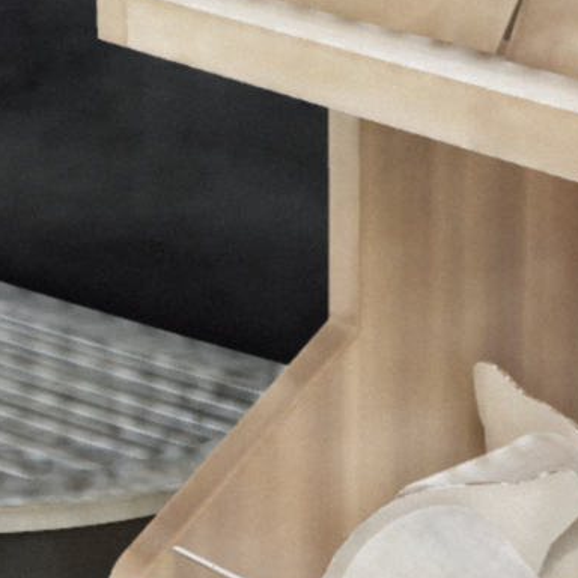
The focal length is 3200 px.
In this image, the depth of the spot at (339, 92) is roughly 0.415 metres.
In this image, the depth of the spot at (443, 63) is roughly 0.405 metres.
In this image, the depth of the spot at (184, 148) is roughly 0.633 metres.
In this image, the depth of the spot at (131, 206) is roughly 0.648 metres.
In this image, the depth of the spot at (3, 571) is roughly 0.545 metres.
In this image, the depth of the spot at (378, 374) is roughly 0.497 metres.
